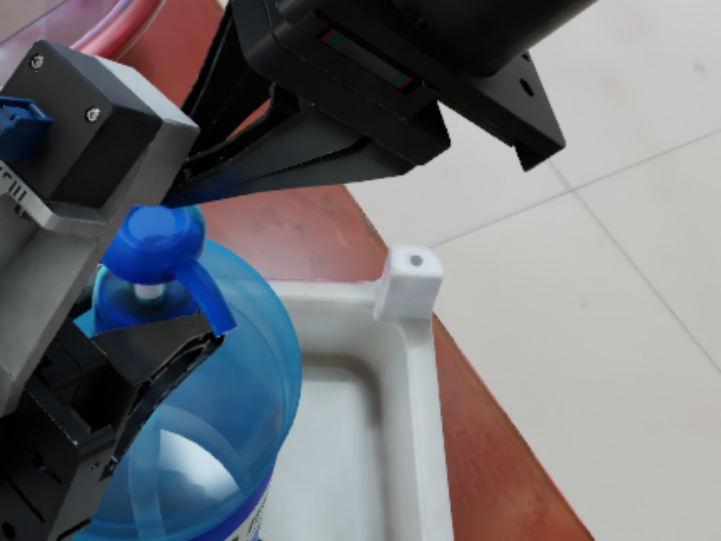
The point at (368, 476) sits 65.8 centimeters from the camera.
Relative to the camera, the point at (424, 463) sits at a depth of 61.9 centimeters.
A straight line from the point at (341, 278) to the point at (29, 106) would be 43.2 centimeters long.
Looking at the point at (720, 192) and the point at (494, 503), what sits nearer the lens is the point at (494, 503).
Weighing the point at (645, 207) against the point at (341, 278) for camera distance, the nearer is the point at (341, 278).
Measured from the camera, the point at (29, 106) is 31.0 centimeters away.
